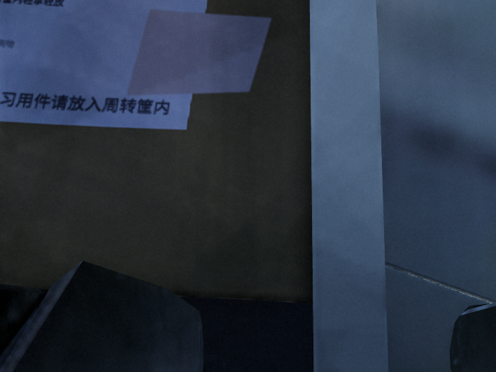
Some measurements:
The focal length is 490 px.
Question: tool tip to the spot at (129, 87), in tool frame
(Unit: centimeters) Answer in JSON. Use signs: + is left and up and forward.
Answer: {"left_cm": 4.3, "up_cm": 2.1, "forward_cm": 5.3}

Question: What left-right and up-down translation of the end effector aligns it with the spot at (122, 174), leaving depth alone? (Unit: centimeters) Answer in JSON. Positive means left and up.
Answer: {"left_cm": 4.3, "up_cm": 0.4}

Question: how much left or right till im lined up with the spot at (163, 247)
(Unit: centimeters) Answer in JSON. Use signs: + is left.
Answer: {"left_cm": 3.3}

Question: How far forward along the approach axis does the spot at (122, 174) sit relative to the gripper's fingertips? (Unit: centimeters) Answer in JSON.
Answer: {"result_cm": 4.0}

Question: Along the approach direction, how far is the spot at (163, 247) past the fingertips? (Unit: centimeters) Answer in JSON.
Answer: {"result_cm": 3.0}

